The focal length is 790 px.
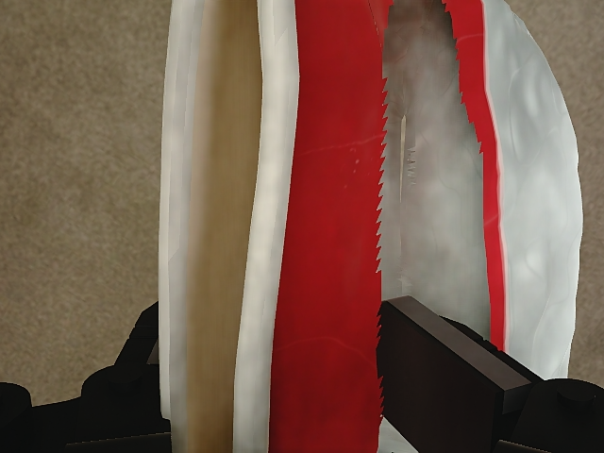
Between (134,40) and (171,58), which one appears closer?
(171,58)

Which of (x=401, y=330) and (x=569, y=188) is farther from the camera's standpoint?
(x=569, y=188)

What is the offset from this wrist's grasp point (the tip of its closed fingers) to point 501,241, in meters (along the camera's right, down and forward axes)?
(0.038, -0.018, -0.005)

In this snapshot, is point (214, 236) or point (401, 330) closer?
point (214, 236)

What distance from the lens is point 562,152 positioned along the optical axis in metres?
0.15

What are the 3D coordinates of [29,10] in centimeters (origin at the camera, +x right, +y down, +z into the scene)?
(-12.2, -9.7, 35.5)

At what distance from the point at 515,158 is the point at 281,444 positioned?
0.07 meters

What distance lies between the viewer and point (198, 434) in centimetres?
11.2

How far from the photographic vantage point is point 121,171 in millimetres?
380

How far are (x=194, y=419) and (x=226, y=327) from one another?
1.3 centimetres

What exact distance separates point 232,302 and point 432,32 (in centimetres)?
7.7

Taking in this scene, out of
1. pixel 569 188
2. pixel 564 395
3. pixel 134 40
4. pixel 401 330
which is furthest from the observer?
pixel 134 40

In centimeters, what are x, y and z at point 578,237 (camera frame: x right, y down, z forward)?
(5.7, 0.2, 16.2)

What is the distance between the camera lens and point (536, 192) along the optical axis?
0.15 metres

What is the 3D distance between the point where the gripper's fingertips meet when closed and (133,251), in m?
0.26

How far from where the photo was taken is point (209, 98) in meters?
0.09

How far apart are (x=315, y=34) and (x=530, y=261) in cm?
7.9

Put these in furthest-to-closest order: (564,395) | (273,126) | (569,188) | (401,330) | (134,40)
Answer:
(134,40), (569,188), (401,330), (564,395), (273,126)

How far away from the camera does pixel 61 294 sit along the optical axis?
403 millimetres

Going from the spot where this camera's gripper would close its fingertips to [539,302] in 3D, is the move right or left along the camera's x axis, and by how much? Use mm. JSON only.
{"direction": "right", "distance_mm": 47}

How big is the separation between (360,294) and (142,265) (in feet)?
0.96

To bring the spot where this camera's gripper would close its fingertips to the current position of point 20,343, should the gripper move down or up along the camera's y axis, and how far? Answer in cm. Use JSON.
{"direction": "down", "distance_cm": 4.0}

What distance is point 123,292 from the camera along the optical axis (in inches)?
15.82

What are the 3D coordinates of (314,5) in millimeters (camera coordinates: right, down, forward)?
(2, -26, 93)

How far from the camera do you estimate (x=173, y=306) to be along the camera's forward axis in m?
0.10

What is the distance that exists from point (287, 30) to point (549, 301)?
10.3 centimetres

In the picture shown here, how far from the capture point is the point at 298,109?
0.09m
